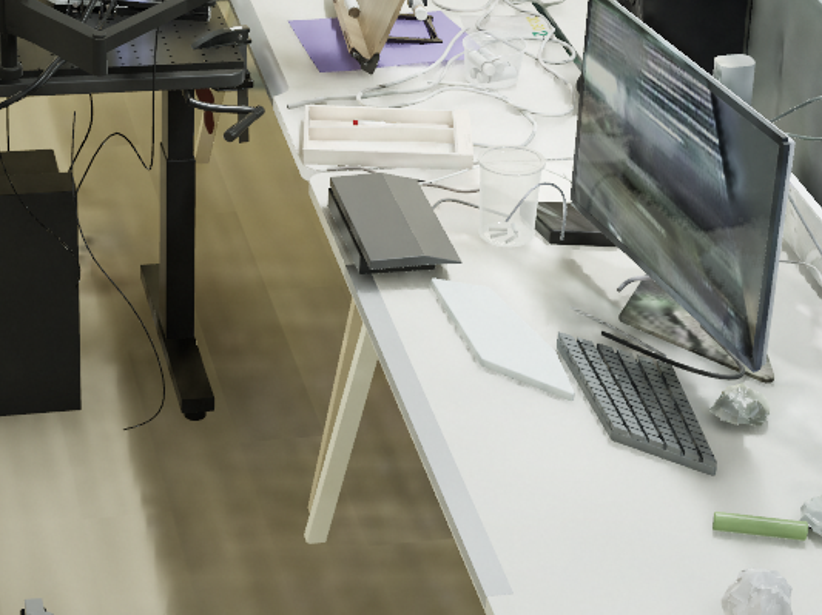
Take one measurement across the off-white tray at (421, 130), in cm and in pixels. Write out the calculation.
True span ≈ 29.3 cm
Edge pixels: (303, 134), (471, 140)
Span in the image = √((471 − 303)² + (140 − 134)²) = 168 px
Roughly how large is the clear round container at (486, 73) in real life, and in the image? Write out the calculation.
True span ≈ 10.7 cm
Edge pixels: (464, 60), (522, 60)
Span in the image = 522 − 464 = 58 px
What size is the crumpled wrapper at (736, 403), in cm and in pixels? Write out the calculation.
True span ≈ 7.3 cm
Edge pixels: (720, 394), (765, 420)
Span in the image = √((765 − 720)² + (420 − 394)²) = 52 px
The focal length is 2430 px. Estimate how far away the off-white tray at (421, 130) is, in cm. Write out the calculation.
Distance = focal length × true span / span in the image = 2430 × 29.3 / 168 = 423.8 cm
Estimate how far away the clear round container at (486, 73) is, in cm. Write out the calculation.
Distance = focal length × true span / span in the image = 2430 × 10.7 / 58 = 448.3 cm
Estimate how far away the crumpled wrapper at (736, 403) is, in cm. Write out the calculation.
Distance = focal length × true span / span in the image = 2430 × 7.3 / 52 = 341.1 cm
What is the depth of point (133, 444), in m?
4.689
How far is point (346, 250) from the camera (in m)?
3.876
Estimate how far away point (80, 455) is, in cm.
464.5
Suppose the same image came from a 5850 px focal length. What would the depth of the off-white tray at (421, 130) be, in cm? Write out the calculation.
Distance = focal length × true span / span in the image = 5850 × 29.3 / 168 = 1020.3 cm
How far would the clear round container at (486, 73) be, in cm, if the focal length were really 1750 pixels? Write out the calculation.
Distance = focal length × true span / span in the image = 1750 × 10.7 / 58 = 322.8 cm
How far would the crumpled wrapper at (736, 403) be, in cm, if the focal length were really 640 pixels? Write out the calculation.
Distance = focal length × true span / span in the image = 640 × 7.3 / 52 = 89.8 cm
